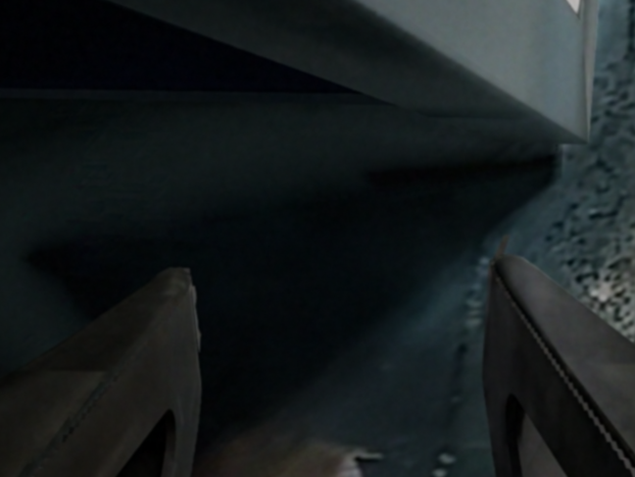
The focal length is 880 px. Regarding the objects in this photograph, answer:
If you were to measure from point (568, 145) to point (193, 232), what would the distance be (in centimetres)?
14.5

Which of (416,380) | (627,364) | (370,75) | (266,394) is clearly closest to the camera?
(627,364)

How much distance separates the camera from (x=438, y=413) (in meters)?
0.301

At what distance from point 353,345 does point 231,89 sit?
10.0 cm

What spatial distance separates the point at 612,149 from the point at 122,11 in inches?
6.60

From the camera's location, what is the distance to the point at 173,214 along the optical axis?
346mm

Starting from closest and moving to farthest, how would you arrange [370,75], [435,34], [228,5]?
1. [228,5]
2. [435,34]
3. [370,75]

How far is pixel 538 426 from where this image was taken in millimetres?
81

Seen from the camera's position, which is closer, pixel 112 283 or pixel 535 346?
pixel 535 346

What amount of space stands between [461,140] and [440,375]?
0.080 metres

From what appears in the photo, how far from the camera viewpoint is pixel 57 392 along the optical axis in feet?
0.233

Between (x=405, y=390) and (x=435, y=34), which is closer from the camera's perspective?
(x=435, y=34)

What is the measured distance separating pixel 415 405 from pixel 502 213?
0.240ft

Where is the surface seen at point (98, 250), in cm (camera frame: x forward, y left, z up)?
(36.1, 8.8, -0.5)

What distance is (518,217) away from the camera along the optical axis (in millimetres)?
289

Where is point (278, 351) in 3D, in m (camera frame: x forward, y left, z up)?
(0.326, 0.014, -0.042)

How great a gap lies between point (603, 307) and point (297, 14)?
20.3 cm

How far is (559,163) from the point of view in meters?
0.283

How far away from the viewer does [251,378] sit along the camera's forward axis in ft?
1.087

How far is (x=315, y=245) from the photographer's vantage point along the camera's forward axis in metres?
0.320

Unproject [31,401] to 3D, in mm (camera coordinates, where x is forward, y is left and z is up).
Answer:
(69, 22, -13)

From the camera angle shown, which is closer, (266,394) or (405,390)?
(405,390)

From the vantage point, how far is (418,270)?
0.303 m
